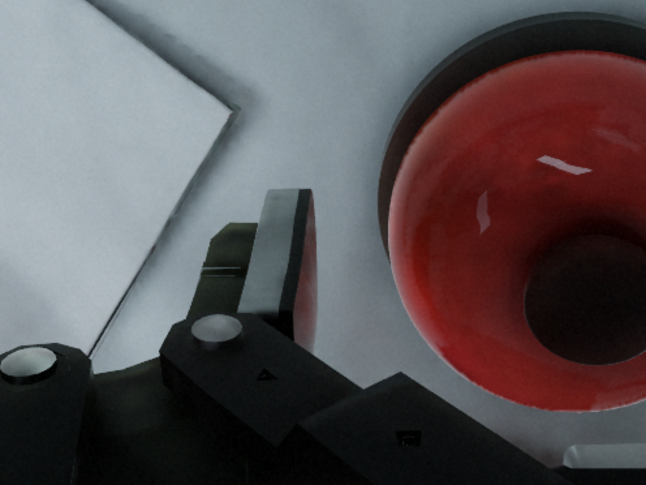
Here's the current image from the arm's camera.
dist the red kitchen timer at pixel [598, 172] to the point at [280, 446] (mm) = 85
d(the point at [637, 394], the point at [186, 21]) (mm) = 104
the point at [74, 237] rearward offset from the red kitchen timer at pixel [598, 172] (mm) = 49
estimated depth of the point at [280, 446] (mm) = 98
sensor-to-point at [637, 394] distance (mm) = 183
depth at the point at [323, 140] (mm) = 205
